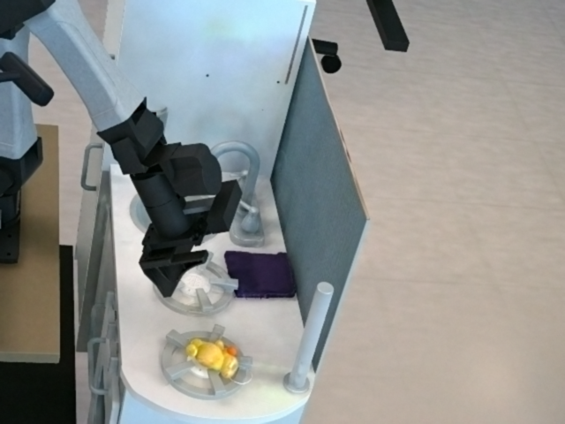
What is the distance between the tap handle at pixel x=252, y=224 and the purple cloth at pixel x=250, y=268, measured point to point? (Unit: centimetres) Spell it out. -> Nine centimetres
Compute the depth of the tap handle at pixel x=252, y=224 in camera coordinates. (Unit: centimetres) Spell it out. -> One hundred ninety-eight centimetres
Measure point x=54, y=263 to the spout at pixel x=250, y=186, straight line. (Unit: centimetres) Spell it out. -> Forty-one centimetres
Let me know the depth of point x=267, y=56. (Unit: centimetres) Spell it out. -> One hundred ninety-eight centimetres
